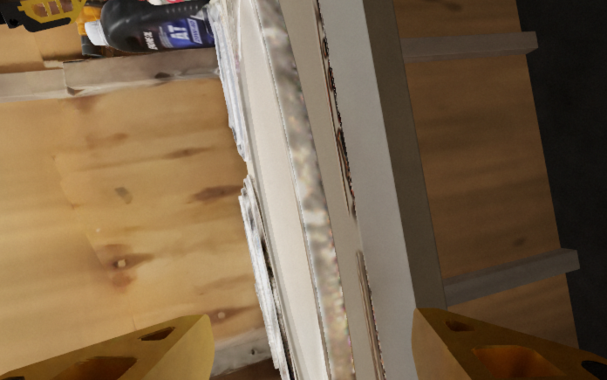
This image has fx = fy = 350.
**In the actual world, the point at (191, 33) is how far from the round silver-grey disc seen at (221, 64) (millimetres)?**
74 mm.

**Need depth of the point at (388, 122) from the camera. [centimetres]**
25.0 cm.

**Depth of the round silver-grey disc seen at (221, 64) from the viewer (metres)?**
0.714 m.

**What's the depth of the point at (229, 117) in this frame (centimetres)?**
74.3 cm.

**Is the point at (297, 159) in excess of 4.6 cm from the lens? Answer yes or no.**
Yes.

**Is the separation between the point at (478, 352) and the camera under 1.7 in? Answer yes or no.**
No.

